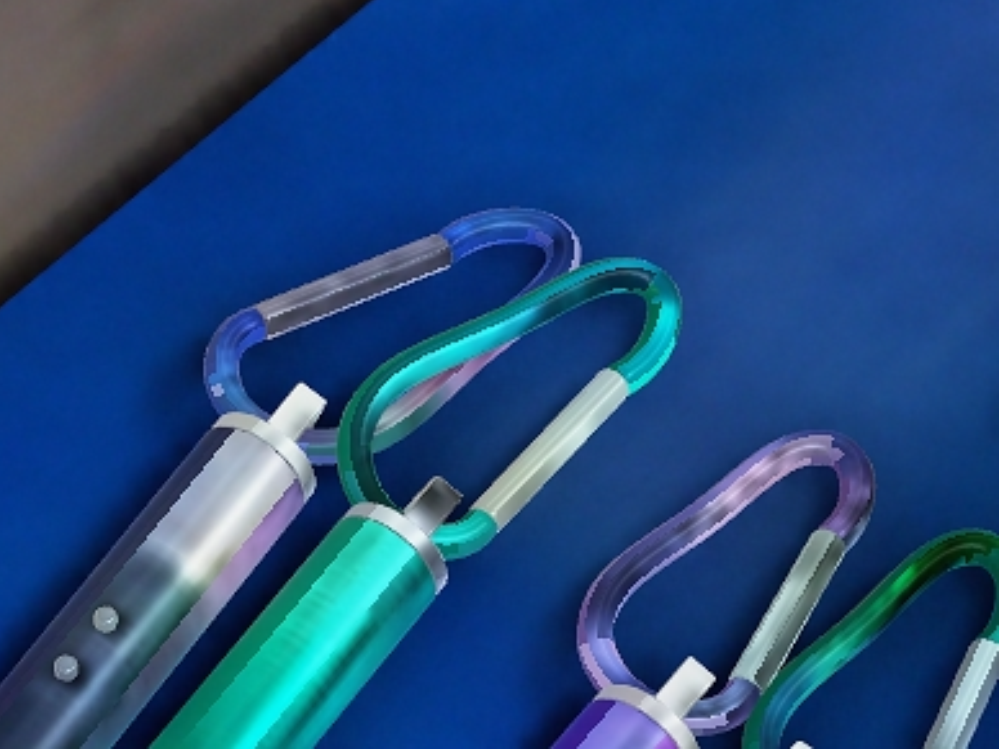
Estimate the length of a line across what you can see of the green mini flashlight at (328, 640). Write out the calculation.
True size ≈ 1.3 cm
Edge pixels: (275, 596), (370, 675)
Apparent size = sqrt((370 - 275)^2 + (675 - 596)^2) = 124 px
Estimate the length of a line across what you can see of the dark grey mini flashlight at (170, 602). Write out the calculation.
True size ≈ 1.3 cm
Edge pixels: (108, 551), (205, 630)
Apparent size = sqrt((205 - 108)^2 + (630 - 551)^2) = 125 px
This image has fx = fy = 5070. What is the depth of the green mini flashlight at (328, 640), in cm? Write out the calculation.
Distance = focal length * true size / apparent size = 5070 * 1.3 / 124 = 53.2 cm
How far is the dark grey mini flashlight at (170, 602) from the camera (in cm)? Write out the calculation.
Distance = focal length * true size / apparent size = 5070 * 1.3 / 125 = 52.7 cm
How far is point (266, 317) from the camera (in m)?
0.54
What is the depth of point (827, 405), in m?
0.55
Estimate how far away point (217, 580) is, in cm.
52.1
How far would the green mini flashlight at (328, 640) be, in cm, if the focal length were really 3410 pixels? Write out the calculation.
Distance = focal length * true size / apparent size = 3410 * 1.3 / 124 = 35.8 cm
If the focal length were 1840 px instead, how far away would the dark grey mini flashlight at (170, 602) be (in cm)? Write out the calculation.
Distance = focal length * true size / apparent size = 1840 * 1.3 / 125 = 19.1 cm
